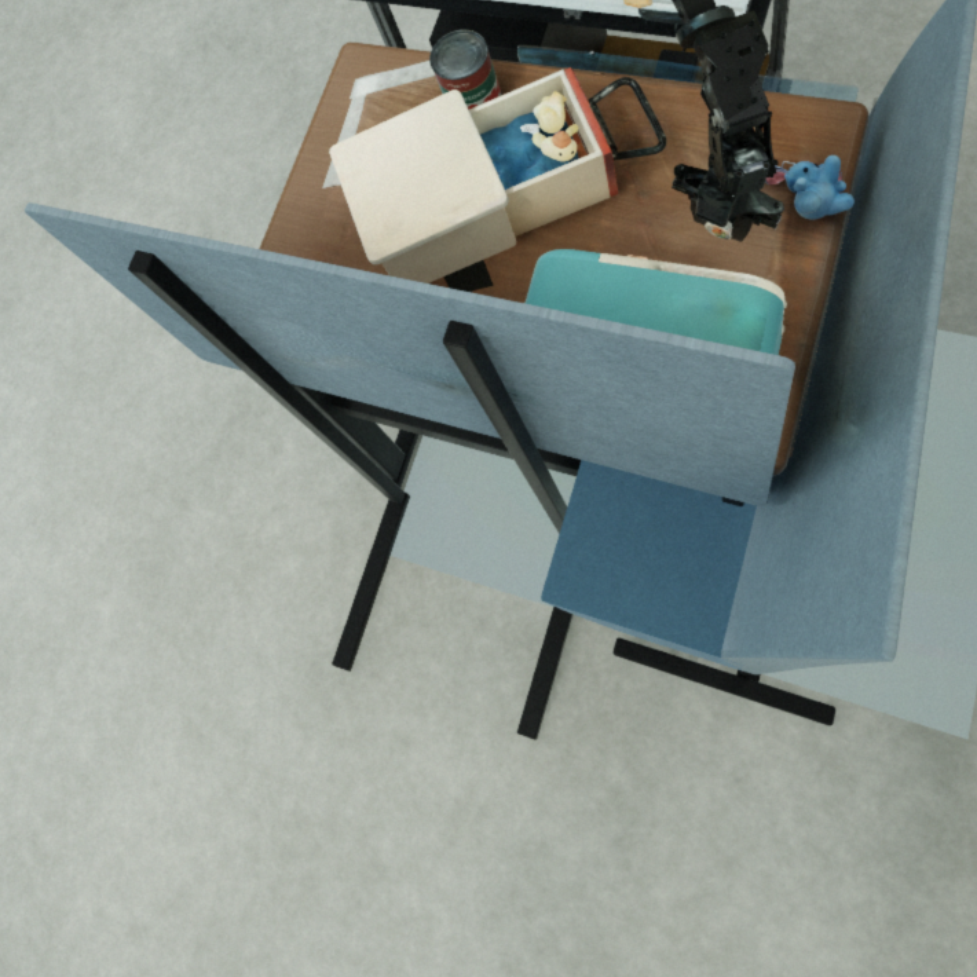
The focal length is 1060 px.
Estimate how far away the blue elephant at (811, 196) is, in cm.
106.0
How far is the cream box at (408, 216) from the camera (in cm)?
104.6
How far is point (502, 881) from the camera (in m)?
1.494
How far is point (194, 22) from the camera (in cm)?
226.5
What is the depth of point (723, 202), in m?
0.881
